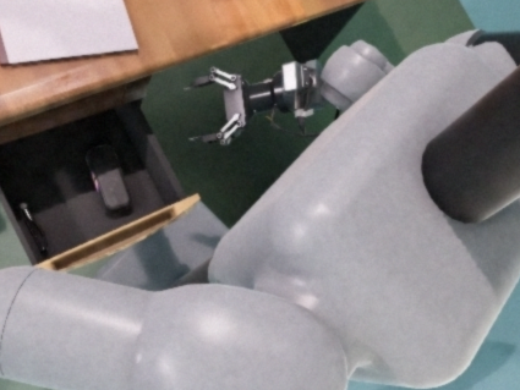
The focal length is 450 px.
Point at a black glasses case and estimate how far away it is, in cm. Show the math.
Location: (99, 165)
Edges: (97, 146), (120, 211)
Apparent size = √((120 − 97)² + (211 − 146)²) = 69 px
Physical size ≈ 15.0 cm
Distance = focal length × physical size / apparent size = 450 × 15.0 / 69 = 97.8 cm
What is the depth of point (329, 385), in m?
0.290
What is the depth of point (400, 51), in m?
1.981
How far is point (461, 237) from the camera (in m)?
0.340
